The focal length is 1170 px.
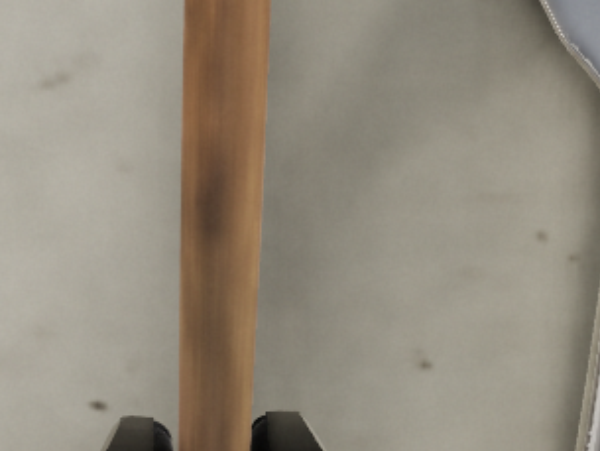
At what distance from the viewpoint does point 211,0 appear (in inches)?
3.69

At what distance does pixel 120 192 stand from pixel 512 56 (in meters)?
0.05

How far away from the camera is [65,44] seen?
0.454 ft

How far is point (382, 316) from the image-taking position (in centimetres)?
14.8

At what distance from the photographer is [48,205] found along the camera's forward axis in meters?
0.14

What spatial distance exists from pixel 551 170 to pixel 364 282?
0.089ft

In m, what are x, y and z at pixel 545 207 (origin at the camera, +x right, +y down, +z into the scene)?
(0.031, -0.002, 0.147)

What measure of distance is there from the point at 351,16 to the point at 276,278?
0.03 meters

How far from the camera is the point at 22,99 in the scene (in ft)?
0.46

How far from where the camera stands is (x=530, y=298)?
0.490ft

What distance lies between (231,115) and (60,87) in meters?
0.05

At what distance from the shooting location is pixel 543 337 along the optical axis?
150 millimetres

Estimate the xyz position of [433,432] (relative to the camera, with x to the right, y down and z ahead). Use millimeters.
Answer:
(17, 27, 151)

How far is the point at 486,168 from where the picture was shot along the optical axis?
146 millimetres

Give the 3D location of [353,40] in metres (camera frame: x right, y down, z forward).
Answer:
(0.006, -0.022, 0.141)

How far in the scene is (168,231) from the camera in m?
0.14
